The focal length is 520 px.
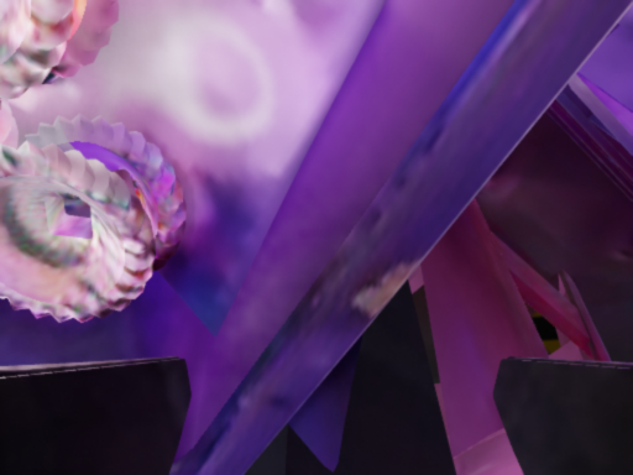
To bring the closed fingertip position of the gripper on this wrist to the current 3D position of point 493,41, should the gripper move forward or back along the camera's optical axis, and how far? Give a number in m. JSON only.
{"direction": "back", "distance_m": 0.020}

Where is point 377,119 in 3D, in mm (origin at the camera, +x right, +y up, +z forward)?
(15, 29, 128)

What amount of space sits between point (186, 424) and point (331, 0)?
0.142 meters

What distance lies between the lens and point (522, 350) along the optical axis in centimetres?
47.5

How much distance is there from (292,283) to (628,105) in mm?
124

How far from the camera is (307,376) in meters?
0.139

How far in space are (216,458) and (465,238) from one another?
0.486 meters

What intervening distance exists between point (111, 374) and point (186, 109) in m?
0.127

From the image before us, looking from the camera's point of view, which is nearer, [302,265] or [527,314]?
[302,265]

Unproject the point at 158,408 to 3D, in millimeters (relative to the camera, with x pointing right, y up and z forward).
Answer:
(-29, -31, 94)

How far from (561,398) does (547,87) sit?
0.184ft

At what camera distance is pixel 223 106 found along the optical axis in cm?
17.7

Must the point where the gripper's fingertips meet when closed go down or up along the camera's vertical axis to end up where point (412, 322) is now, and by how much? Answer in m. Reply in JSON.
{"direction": "down", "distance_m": 0.046}

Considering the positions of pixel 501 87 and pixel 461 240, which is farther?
pixel 461 240

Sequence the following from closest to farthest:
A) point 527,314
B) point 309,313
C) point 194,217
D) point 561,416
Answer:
point 561,416, point 309,313, point 194,217, point 527,314

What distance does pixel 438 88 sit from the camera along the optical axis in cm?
10.6

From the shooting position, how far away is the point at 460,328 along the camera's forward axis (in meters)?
0.511

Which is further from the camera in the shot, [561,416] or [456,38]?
[456,38]

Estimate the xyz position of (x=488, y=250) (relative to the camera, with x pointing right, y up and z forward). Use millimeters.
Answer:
(196, -15, 593)

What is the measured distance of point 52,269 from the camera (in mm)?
170

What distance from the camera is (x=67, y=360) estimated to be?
176 mm

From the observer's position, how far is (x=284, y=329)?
13.3 centimetres

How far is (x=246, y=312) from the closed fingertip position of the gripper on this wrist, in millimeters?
56

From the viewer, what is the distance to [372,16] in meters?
0.158

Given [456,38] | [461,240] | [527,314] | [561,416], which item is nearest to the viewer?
[561,416]

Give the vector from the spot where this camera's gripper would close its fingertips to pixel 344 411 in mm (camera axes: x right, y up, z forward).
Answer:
(3, -24, 49)

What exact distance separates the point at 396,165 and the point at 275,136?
0.072 metres
